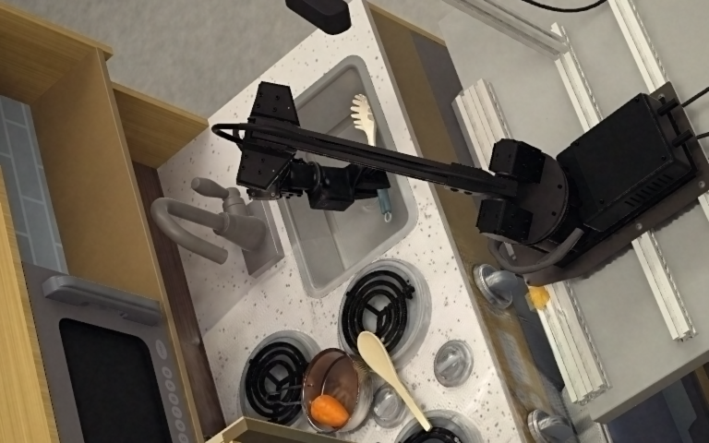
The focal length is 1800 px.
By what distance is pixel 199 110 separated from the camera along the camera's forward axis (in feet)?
10.842

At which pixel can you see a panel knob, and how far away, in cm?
(495,278), 204.1 cm

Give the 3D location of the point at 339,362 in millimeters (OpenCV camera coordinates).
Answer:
(-18, 163, 2094)

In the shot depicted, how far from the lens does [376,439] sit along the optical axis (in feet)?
6.709

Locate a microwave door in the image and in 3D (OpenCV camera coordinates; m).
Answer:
(96,372), at (-0.263, 0.154, 1.838)

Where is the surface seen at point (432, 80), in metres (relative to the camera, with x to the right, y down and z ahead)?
(0.098, -0.177, 2.266)

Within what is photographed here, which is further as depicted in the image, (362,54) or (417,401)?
(362,54)

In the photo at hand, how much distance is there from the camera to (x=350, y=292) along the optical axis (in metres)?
2.101

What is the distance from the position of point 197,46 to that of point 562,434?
5.206 feet

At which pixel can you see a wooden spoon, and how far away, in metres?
(376,361), 2.045 metres

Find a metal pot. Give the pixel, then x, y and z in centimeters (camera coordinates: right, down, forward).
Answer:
(320,374), at (-3.9, 17.8, 210.1)

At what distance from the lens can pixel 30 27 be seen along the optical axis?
2.098 meters

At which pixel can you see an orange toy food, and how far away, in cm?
(337,412), 205.0 cm

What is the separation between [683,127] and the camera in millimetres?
1836

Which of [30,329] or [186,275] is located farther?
[186,275]

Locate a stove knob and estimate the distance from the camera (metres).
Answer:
(451,365), 1.985 metres

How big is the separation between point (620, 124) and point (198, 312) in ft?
2.275

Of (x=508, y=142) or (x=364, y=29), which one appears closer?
(x=508, y=142)

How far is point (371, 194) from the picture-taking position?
2.181m

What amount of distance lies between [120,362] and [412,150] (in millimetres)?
454

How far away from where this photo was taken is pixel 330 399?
2063 millimetres

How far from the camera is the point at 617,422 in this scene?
84.58 inches

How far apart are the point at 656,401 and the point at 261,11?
128.6cm
